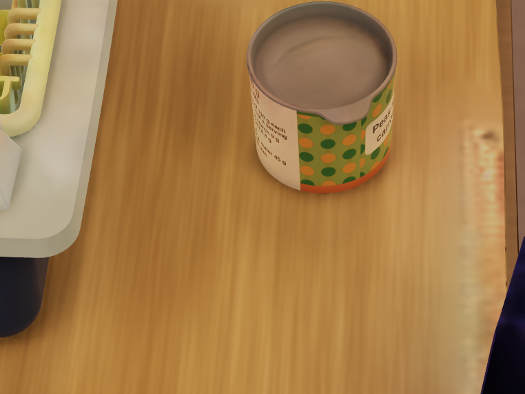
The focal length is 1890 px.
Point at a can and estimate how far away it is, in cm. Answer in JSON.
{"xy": [305, 110], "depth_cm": 78.2}
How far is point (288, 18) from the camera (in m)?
0.821
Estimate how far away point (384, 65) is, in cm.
80.9
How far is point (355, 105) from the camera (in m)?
0.783
